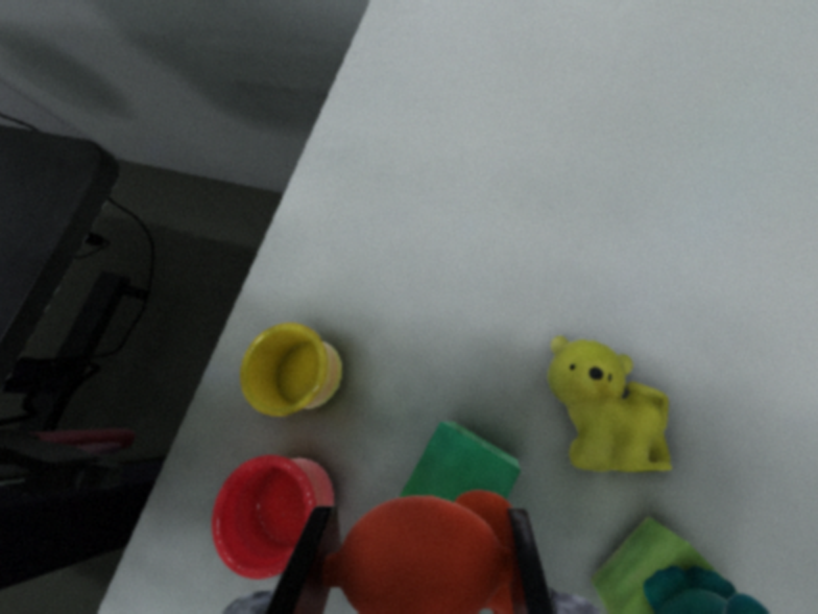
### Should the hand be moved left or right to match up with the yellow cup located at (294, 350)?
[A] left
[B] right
A

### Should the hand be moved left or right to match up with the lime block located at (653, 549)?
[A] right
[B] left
A

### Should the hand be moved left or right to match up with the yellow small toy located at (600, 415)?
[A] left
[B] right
B

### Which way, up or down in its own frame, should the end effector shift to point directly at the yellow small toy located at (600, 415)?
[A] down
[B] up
A

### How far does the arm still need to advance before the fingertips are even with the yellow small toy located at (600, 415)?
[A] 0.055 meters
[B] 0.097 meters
B

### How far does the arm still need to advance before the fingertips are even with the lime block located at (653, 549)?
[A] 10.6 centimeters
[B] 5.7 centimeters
B

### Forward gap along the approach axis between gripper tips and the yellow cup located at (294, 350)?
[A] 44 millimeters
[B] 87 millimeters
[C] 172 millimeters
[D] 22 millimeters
C

